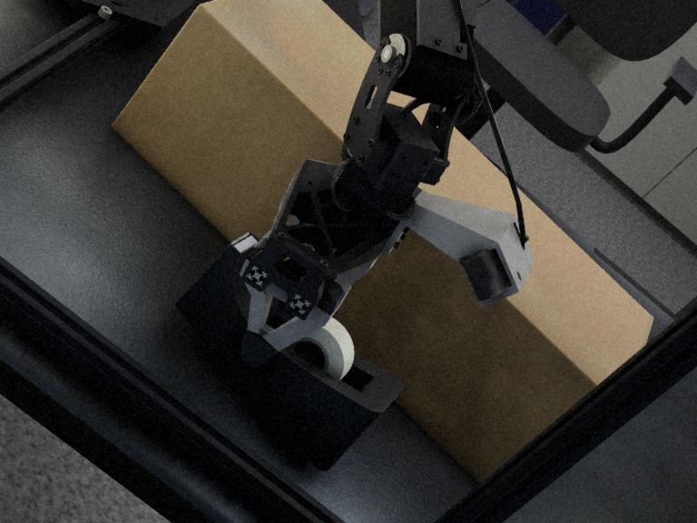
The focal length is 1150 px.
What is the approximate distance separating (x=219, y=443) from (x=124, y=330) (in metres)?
0.104

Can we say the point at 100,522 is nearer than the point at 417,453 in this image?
No

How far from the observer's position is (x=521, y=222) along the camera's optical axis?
703 mm

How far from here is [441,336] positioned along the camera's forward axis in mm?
854

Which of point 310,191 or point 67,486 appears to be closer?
point 310,191

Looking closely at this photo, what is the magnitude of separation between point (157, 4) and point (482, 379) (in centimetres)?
44.8

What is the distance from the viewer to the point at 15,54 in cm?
88.1

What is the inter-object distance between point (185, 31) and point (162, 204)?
13.0 centimetres

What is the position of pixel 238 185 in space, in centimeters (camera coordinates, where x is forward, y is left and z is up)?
(87.2, 8.4, 5.7)

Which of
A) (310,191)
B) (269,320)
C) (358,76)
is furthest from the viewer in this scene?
(358,76)

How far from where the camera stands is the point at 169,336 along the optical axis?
77.0 centimetres

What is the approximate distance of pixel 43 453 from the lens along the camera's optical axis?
64.24 inches

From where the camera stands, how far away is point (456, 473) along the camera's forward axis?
0.876 m

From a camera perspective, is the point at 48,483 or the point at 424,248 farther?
the point at 48,483

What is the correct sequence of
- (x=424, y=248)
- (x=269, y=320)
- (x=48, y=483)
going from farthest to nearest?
(x=48, y=483)
(x=424, y=248)
(x=269, y=320)

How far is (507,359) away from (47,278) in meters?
0.332

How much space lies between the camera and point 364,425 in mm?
735

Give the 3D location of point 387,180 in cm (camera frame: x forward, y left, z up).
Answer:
(67.1, -2.3, 4.7)

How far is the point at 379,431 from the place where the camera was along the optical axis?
849 mm

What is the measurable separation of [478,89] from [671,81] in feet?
6.501

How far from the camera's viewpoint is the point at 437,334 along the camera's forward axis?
85.5 cm

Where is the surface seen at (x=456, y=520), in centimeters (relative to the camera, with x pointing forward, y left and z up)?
(68.1, -6.4, -15.3)

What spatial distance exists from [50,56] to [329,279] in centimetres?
33.4
